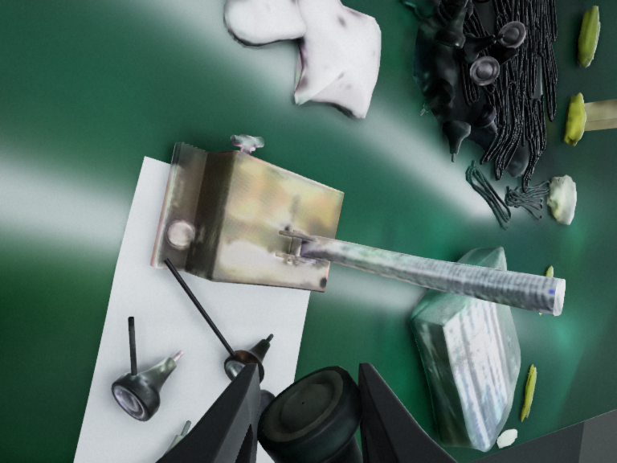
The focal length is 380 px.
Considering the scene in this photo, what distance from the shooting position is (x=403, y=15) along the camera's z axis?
344 millimetres

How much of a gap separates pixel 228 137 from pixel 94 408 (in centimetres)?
16.8

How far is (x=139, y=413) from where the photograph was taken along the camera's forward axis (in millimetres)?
196

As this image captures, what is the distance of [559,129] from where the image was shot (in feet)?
2.097

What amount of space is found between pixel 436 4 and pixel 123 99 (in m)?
0.287

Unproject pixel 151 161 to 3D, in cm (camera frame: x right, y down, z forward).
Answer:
(-8.6, -3.8, 20.6)

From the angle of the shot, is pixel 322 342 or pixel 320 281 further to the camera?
pixel 322 342

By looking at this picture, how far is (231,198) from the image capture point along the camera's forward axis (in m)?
0.195

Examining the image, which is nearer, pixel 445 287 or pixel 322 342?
pixel 445 287

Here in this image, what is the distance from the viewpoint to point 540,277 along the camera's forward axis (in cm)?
12.8

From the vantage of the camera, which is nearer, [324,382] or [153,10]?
[324,382]

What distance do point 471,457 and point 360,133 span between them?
0.455 metres

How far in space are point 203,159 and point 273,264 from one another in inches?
2.81

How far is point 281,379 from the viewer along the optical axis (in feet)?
0.895

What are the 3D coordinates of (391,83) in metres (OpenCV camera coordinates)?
(0.075, -0.132, 0.339)

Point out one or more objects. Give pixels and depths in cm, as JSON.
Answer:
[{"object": "dark flared cone", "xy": [255, 356], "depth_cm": 23.4}, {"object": "crumpled white cloth", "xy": [322, 43], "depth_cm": 25.7}, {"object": "dark bell-shaped cone", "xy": [145, 403], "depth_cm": 18.6}]

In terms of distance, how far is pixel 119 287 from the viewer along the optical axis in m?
0.199

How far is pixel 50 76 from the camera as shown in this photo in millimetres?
175
